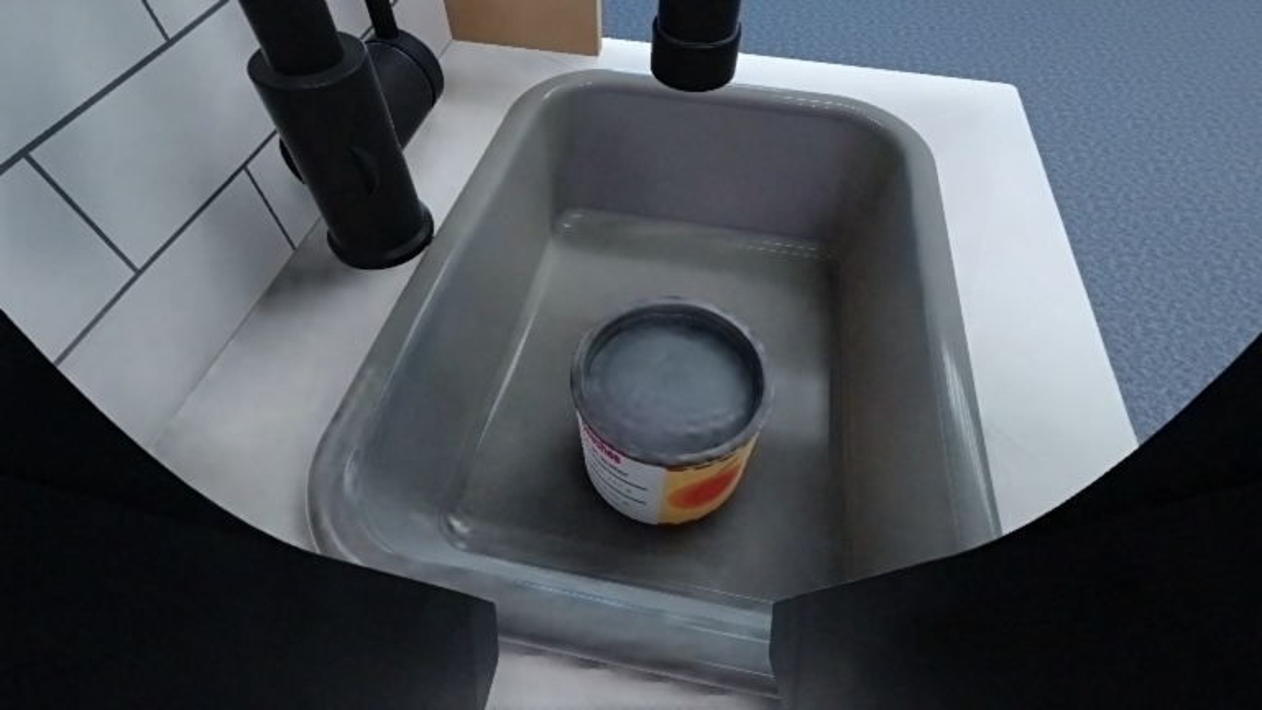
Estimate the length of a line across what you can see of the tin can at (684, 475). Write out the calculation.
Physical size ≈ 5.3 cm
Edges: (586, 464), (737, 482)
Size in the image = √((737 - 586)² + (482 - 464)²) = 152 px
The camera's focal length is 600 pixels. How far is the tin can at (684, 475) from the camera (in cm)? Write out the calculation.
Distance = focal length · physical size / size in the image = 600 · 5.3 / 152 = 20.9 cm
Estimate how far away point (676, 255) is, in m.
0.297
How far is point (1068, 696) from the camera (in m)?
0.036
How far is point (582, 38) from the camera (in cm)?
28.2
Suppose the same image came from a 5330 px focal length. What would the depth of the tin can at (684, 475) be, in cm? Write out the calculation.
Distance = focal length · physical size / size in the image = 5330 · 5.3 / 152 = 185.8 cm
